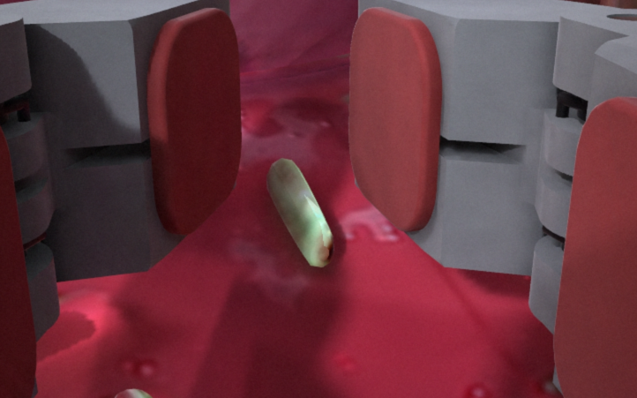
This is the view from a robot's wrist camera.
Query: Is the spot at pixel column 379, row 73 or the spot at pixel column 9, row 296 the nearer one?
Result: The spot at pixel column 9, row 296
Query: What's the z-distance of the spot at pixel column 455, row 56 from the camera?
Result: About 10.0 centimeters
Query: What is the distance between the camera and the spot at pixel column 115, row 78?
Result: About 9.8 centimeters
Query: Report the point-to-point distance between the spot at pixel column 455, row 56 and the spot at pixel column 379, row 73.
Result: About 2.0 centimeters
Query: camera to the spot at pixel column 565, row 63 longer than camera to the spot at pixel column 183, row 154? Yes or no?
Result: No
Query: Along the viewing direction, how far away is the spot at pixel column 526, row 161?
Result: About 10.2 centimeters
Query: Estimate how far the spot at pixel column 115, row 78 lies from the spot at pixel column 526, row 161 in the physical scene.
Result: About 5.3 centimeters
